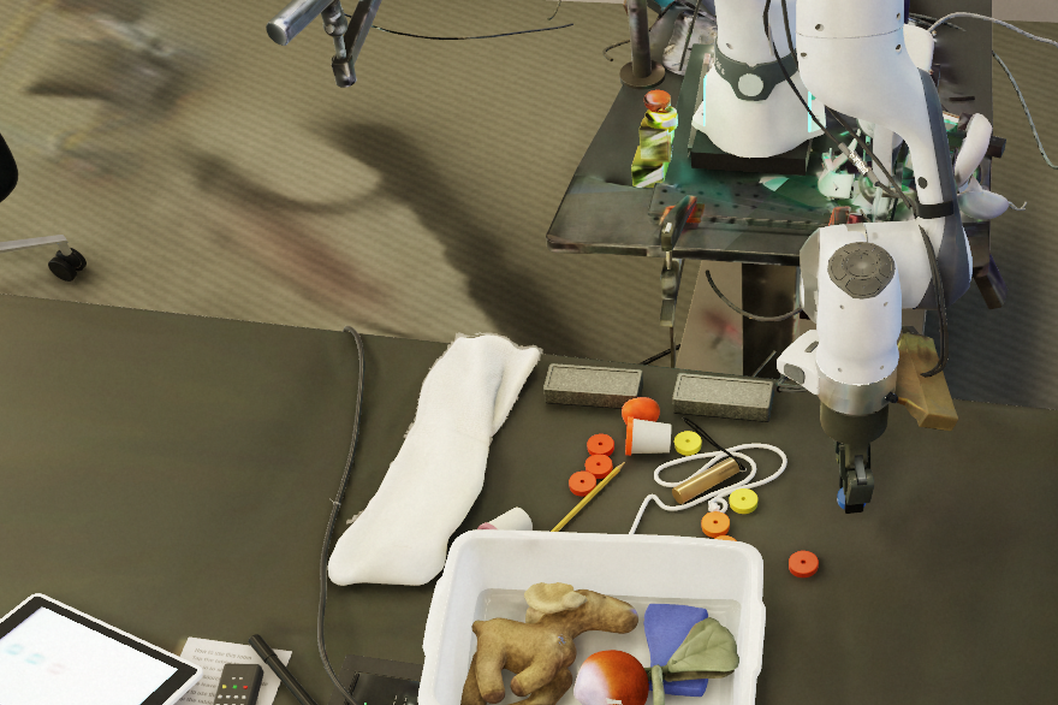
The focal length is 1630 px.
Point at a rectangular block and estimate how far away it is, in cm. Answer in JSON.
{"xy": [743, 397], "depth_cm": 211.0}
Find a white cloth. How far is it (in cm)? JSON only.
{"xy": [402, 539], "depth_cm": 198.7}
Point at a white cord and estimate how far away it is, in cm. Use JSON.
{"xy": [720, 493], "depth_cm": 203.4}
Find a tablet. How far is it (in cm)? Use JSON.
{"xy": [82, 661], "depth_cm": 190.5}
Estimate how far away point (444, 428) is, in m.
2.120
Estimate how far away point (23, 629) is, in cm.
194.5
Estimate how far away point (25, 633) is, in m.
1.940
